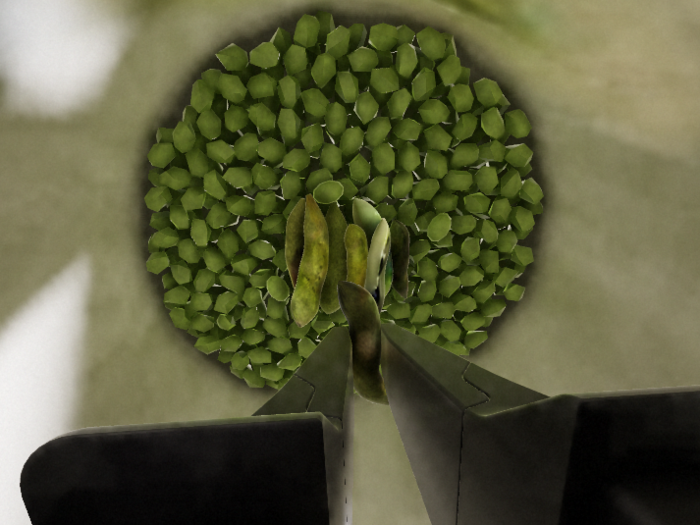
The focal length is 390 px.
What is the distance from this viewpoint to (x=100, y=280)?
152 mm

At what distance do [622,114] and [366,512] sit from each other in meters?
0.179

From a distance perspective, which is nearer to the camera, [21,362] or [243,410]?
[21,362]

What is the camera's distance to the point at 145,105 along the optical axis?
14.9 cm

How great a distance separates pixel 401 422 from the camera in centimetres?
9.1

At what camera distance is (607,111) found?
0.140 m

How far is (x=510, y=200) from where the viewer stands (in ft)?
0.628

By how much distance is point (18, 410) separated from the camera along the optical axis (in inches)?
4.23

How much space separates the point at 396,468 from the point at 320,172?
14.2 centimetres

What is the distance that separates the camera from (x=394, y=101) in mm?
166

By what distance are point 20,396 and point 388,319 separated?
15.1 cm

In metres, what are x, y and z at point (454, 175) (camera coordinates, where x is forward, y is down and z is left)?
(0.178, -0.039, -0.045)

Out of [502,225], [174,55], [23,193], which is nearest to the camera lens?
[23,193]

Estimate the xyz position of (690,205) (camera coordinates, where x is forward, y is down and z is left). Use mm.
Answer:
(128, -17, -103)

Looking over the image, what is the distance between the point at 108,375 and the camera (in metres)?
0.145

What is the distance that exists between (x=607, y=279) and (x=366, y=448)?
0.435 feet

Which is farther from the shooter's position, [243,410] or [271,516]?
[243,410]
